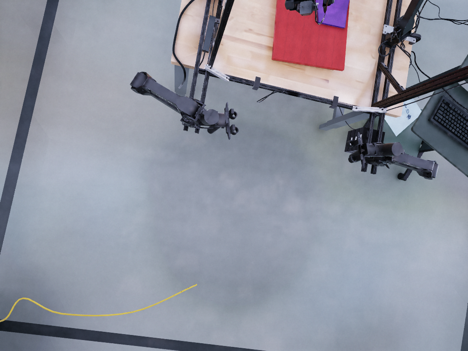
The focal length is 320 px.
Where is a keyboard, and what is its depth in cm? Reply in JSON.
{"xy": [442, 117], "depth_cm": 164.2}
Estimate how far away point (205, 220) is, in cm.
232.4
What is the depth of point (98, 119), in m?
2.201
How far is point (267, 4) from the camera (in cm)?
156.3
